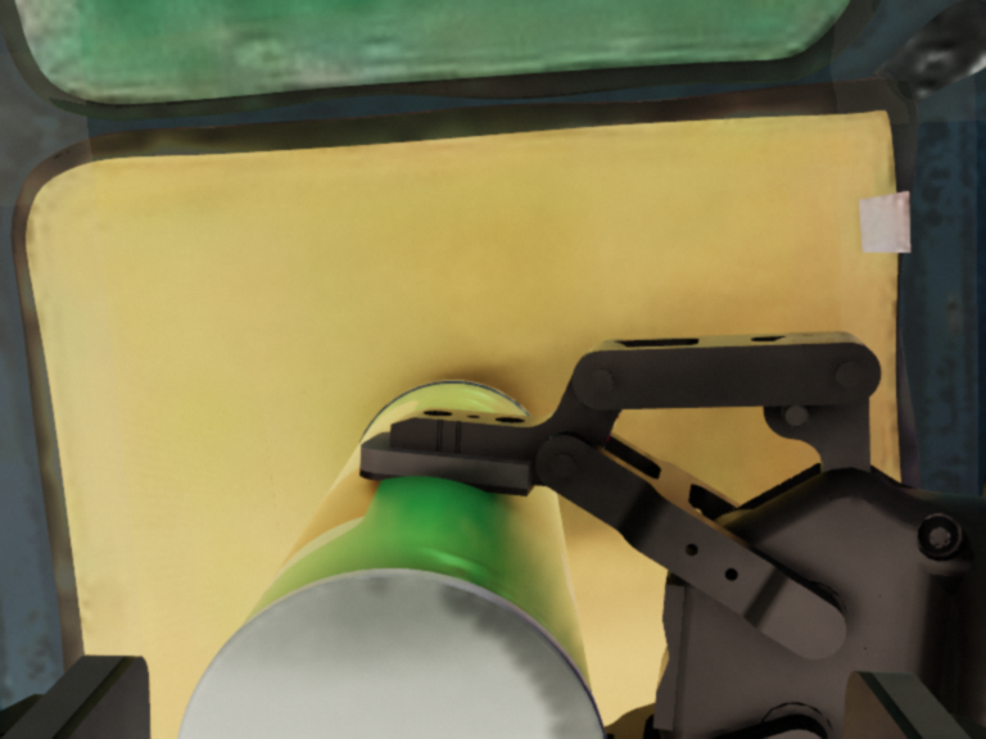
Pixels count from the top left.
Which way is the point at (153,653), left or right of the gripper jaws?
left

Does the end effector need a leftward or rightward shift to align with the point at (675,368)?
right

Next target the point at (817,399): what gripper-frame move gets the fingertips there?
right 2.4 inches / up 1.1 inches / forward 3.2 inches

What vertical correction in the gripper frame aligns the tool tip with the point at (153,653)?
down 3.5 inches

